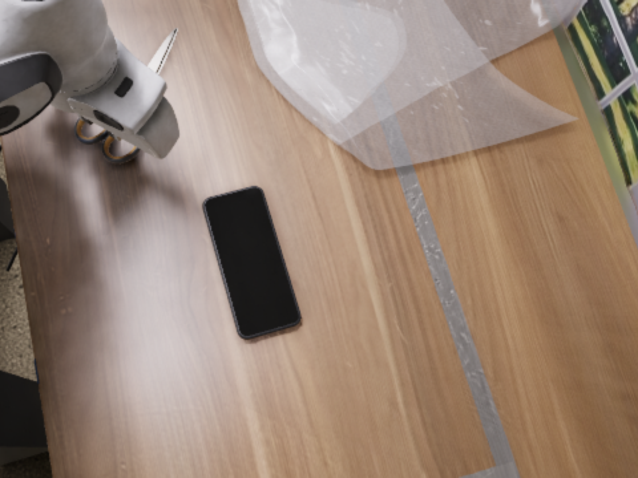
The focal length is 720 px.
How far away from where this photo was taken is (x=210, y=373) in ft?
2.63

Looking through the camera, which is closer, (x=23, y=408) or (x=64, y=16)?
(x=64, y=16)

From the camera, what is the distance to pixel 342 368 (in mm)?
818

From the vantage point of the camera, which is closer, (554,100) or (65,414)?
(65,414)

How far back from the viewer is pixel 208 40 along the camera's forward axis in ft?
3.02

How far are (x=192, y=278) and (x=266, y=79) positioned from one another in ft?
0.90

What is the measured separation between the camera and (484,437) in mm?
811

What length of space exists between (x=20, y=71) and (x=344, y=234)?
417 millimetres

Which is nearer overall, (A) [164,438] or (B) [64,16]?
(B) [64,16]

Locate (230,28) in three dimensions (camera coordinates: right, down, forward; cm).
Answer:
(-11.5, -27.3, 92.9)

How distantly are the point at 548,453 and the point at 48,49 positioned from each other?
26.17 inches

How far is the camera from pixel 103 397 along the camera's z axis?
0.79 meters

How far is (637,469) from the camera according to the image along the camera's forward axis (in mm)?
817

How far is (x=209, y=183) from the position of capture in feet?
2.84

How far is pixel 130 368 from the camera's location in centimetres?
79.7

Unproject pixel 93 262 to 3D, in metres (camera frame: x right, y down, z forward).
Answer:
(-0.261, 0.027, 0.826)

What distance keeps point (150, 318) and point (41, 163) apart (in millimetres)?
232
